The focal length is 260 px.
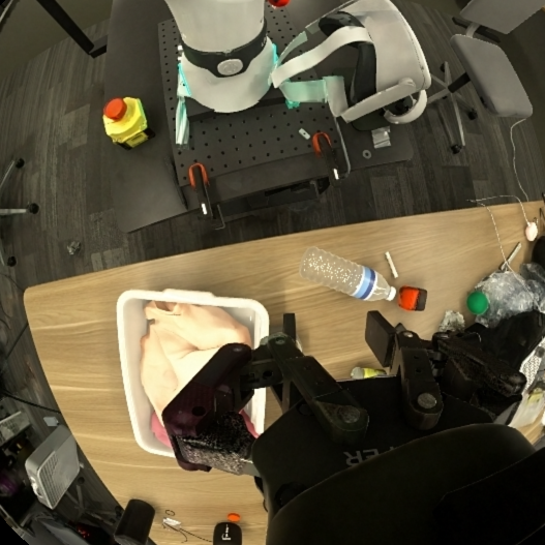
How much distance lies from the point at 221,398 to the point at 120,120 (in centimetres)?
47.1

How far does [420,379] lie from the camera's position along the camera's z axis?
7.8 centimetres

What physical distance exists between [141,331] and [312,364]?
0.47 m

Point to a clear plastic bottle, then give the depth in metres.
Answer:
(361, 282), 0.456 metres

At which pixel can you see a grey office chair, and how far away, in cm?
[481, 71], 68.5 cm

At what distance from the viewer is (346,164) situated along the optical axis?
445 millimetres

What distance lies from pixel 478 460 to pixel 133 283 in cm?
57.0

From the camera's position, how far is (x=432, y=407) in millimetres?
62

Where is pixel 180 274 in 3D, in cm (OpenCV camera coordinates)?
(-18.2, 0.5, 50.0)

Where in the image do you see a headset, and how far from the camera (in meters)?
(379, 28), 0.218 meters

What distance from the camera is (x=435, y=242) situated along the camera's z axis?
0.52m

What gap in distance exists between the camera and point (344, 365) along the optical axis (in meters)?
0.54

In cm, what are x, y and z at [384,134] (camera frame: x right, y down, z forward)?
(21.8, -26.9, 43.6)

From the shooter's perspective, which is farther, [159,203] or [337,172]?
[159,203]

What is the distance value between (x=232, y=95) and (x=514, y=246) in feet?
2.70

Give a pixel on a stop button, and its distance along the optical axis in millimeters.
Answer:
[137,125], 361 millimeters

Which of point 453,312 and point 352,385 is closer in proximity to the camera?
point 352,385

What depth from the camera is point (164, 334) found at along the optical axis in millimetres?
461

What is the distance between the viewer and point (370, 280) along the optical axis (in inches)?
18.02

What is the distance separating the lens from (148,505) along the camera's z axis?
54.6cm
